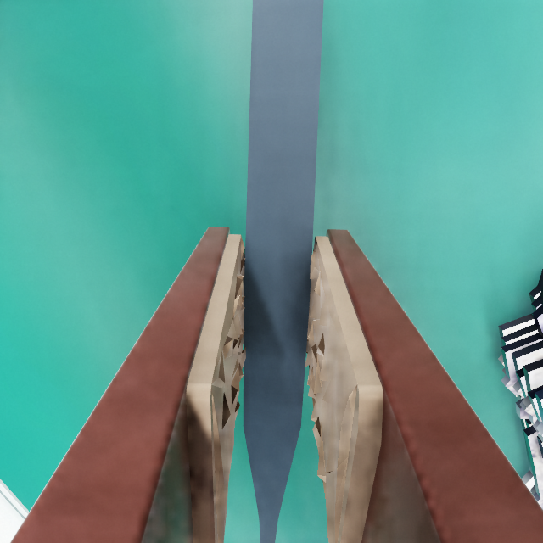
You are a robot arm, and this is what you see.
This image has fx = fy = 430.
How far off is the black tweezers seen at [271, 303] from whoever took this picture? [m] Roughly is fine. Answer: Around 0.07 m.
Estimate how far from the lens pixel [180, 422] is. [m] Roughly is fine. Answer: Around 0.03 m.
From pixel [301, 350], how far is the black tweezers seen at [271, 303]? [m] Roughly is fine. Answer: Around 0.01 m.
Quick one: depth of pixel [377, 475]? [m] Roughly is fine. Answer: Around 0.04 m.
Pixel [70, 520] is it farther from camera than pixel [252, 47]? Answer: No.
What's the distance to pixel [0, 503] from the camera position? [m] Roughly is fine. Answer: Around 0.15 m.
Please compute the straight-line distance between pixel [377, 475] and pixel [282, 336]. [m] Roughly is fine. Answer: Around 0.04 m.
